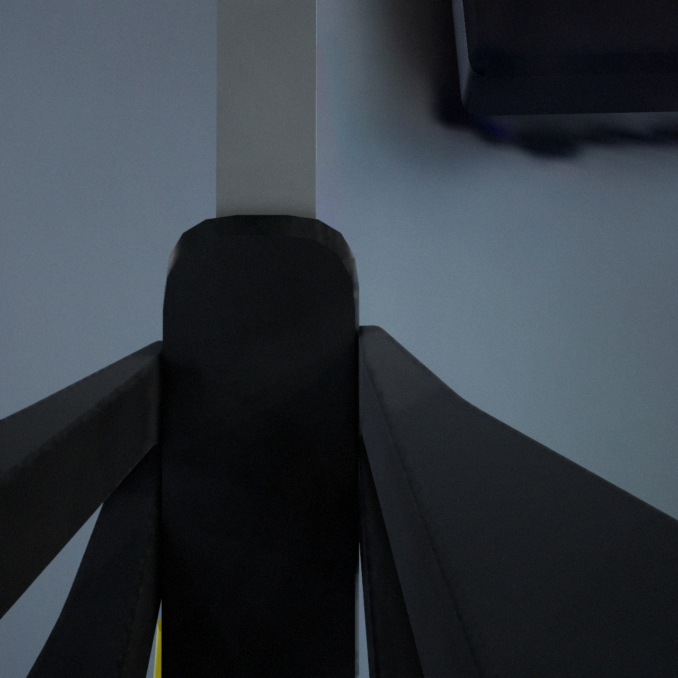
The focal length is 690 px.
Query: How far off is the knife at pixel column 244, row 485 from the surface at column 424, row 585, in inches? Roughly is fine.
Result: 2 inches
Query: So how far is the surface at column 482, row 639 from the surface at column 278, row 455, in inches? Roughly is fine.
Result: 2 inches
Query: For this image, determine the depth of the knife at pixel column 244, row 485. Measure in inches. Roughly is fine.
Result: 3 inches
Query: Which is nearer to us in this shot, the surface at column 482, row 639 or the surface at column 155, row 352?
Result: The surface at column 482, row 639
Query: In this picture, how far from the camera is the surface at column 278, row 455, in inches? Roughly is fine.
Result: 3 inches
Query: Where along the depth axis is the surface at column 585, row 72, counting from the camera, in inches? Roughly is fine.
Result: 7 inches
